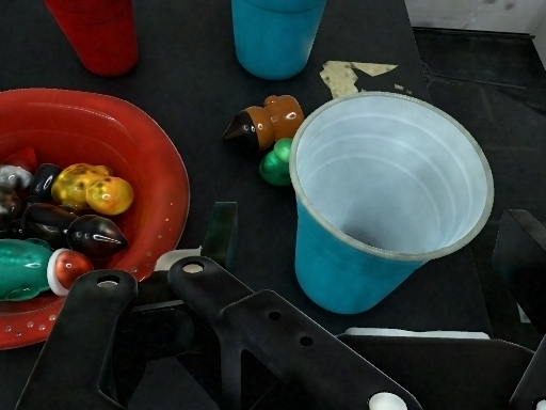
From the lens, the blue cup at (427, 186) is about 0.27 m away.
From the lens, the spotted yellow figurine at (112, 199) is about 0.30 m away.
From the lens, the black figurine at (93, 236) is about 0.28 m away.
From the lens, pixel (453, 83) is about 1.50 m away.
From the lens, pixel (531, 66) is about 1.58 m away.
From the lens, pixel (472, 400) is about 0.08 m away.
